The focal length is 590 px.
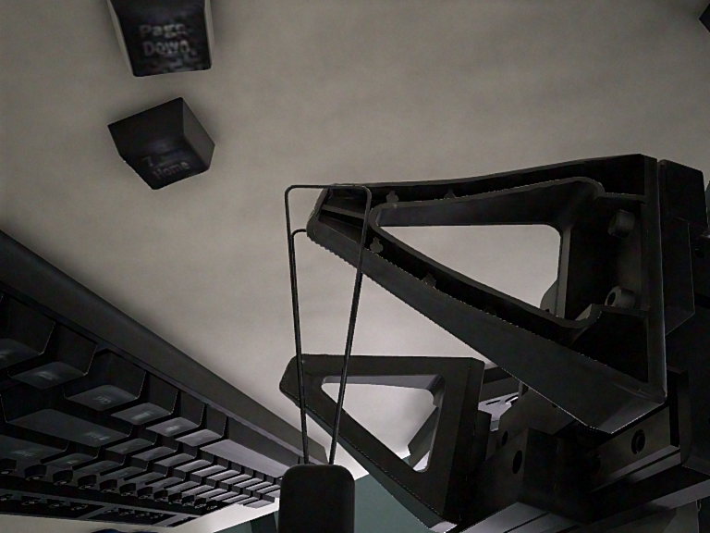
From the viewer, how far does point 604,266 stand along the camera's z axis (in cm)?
13.5

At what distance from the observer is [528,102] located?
6.25 inches

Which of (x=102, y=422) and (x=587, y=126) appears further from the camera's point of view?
(x=102, y=422)

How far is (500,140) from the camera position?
17.0 centimetres

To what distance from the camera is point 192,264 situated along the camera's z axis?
0.595ft

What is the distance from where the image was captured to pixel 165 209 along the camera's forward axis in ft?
0.51

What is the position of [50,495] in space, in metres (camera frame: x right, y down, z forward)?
(-0.144, 0.108, 0.279)

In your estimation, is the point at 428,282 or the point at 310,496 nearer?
the point at 310,496

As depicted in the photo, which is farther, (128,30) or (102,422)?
(102,422)

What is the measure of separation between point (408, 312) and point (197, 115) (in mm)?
154

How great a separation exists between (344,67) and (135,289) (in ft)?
0.33

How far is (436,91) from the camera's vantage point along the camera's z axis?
0.476 feet

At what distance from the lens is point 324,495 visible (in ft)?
0.32

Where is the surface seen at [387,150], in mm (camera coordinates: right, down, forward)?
(9, -31, 160)

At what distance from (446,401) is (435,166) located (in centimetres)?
9.2

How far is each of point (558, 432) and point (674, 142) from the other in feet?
0.35

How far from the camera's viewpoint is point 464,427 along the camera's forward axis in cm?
21.4

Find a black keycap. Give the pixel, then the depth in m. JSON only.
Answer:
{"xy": [172, 143], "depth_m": 0.124}
